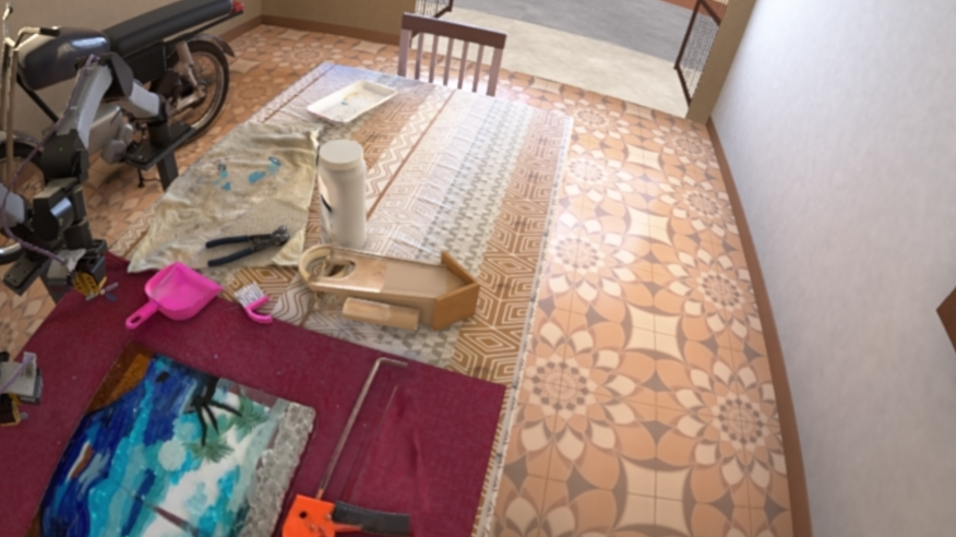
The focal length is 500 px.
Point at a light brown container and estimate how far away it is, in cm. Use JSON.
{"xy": [430, 286], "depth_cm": 83.1}
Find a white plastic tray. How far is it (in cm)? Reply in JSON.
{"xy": [362, 99], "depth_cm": 140.8}
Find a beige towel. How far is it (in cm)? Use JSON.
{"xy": [252, 205], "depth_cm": 97.6}
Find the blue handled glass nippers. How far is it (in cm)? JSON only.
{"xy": [281, 238], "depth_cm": 89.8}
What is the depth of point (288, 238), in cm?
90.3
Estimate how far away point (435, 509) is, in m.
0.605
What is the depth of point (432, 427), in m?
0.702
